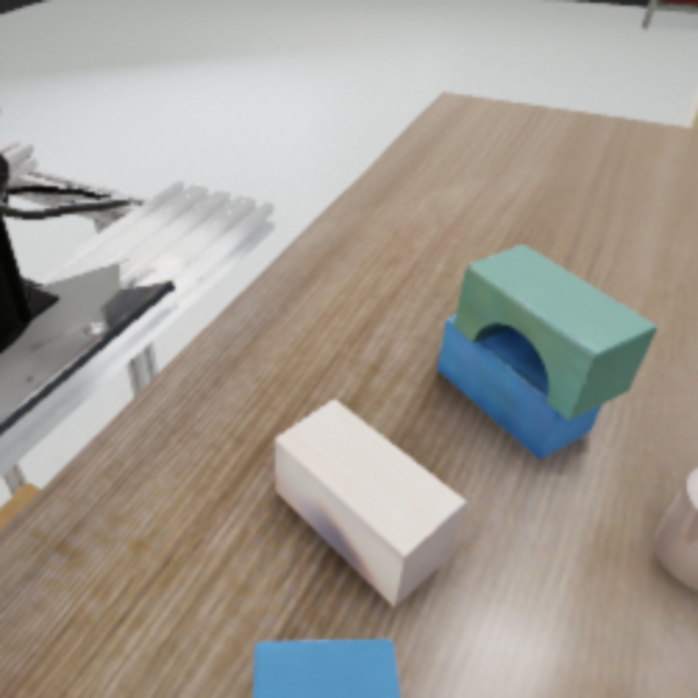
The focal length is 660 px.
[request] Looking at this photo, what's the depth of the natural wood block at pixel column 396, row 535? Answer in a sentence.
[reply] Its depth is about 19.8 cm.
[request] Looking at this photo, what's the depth of the green block at pixel column 579, row 318? Answer in a sentence.
[reply] Its depth is about 23.4 cm.
[request] Looking at this photo, what's the depth of pixel column 57, row 668? Answer in a sentence.
[reply] Its depth is about 18.7 cm.
[request] Looking at this photo, what's the depth of pixel column 31, row 565? Answer in a sentence.
[reply] Its depth is about 21.2 cm.
